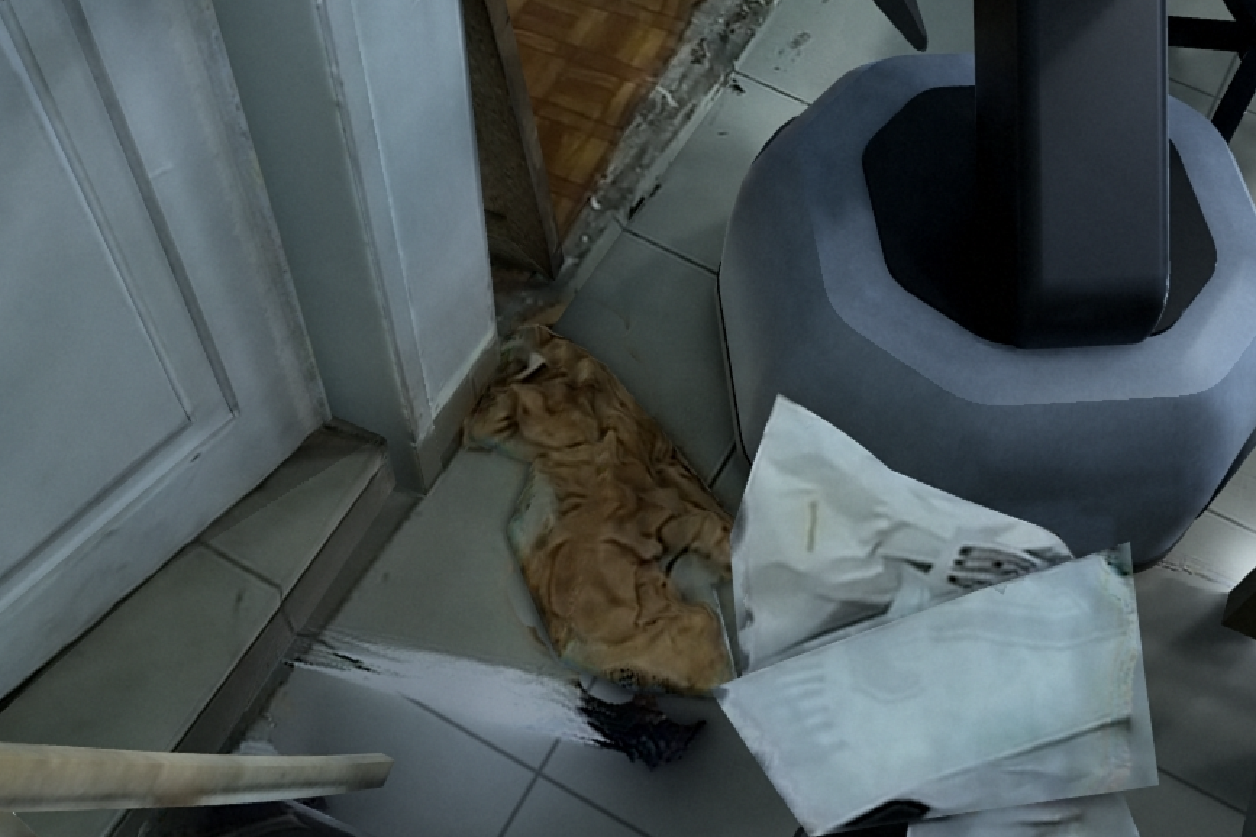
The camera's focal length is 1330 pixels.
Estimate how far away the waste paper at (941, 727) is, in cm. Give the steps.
Actual size ≈ 24.8 cm
Edges: (772, 782), (1142, 663)
Size in pixels = √((1142 − 772)² + (782 − 663)²) = 389 px
Distance = focal length × actual size ÷ size in pixels = 1330 × 24.8 ÷ 389 = 84.8 cm
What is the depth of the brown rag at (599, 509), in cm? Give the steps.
Actual size ≈ 20.7 cm
Edges: (510, 546), (693, 471)
Size in pixels = √((693 − 510)² + (546 − 471)²) = 198 px
Distance = focal length × actual size ÷ size in pixels = 1330 × 20.7 ÷ 198 = 139.0 cm
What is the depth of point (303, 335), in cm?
118.2
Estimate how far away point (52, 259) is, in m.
0.889
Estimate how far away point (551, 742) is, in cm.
126.0
